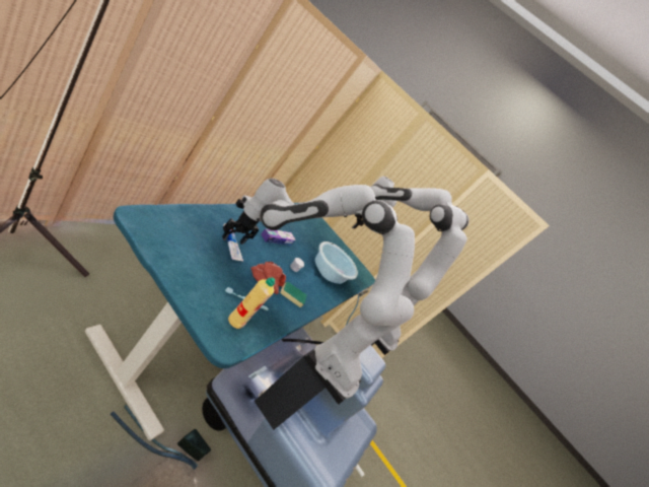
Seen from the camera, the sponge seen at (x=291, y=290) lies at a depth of 1.57m.
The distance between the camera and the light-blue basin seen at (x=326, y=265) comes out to 1.86m.
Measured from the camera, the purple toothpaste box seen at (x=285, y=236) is 1.85m away.
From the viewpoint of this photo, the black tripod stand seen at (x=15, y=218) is 1.61m away.
